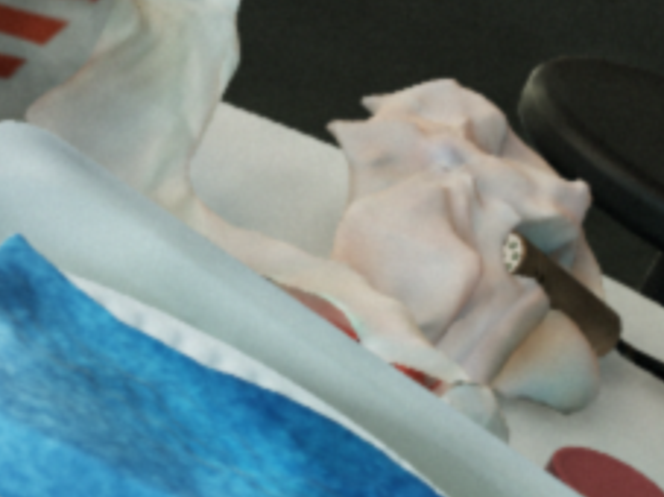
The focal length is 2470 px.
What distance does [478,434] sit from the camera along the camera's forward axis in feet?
1.909

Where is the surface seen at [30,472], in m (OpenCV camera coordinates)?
(-0.056, 0.042, 0.459)

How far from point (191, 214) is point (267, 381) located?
0.419 m

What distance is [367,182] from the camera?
3.412 feet

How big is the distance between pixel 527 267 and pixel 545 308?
0.021 metres

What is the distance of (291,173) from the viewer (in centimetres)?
115.7

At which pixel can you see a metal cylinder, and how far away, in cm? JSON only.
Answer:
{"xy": [542, 267], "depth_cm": 104.7}

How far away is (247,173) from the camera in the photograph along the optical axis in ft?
3.714

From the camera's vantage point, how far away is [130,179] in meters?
0.950

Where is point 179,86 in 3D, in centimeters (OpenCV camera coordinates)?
(-5.9, -6.3, 95.5)

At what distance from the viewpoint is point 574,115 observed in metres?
2.132

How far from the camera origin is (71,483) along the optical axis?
459 millimetres

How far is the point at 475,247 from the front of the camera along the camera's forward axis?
1.025 meters
